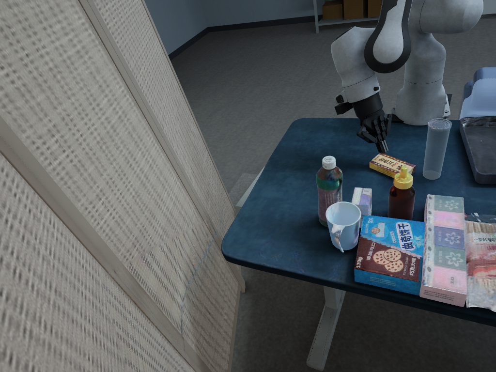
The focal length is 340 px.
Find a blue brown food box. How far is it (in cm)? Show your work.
Location: (379, 240)
Edge pixels: (385, 288), (397, 218)
Span in the image = sqrt((397 - 385)^2 + (288 - 218)^2) = 71 px
Actual span ≈ 16.7 cm
Depth = focal length * actual span / span in the image = 340 * 16.7 / 71 = 80.0 cm
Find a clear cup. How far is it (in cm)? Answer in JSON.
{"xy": [433, 172], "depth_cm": 90.3}
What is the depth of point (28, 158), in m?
0.537
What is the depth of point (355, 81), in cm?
88.0
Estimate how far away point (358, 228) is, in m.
0.768
